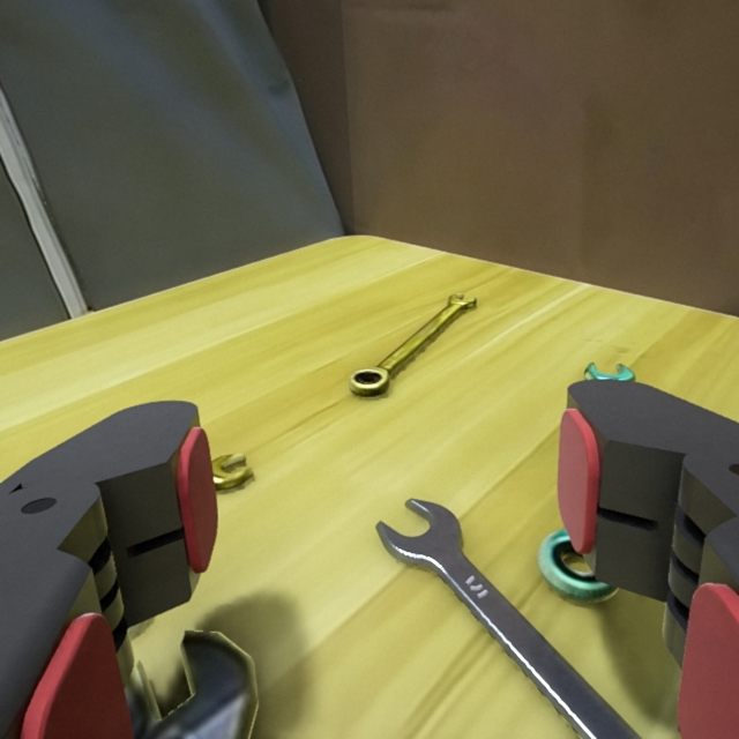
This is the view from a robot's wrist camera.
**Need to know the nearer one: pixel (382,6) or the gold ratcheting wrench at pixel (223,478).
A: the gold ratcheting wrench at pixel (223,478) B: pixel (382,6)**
A

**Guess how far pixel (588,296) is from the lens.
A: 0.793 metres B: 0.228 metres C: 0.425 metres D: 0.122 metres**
C

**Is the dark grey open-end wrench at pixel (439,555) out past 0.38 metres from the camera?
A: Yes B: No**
B

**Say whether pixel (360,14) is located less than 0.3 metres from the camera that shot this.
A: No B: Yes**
A

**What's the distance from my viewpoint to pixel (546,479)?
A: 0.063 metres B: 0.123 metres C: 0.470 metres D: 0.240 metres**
D

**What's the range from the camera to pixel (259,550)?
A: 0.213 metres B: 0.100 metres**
A

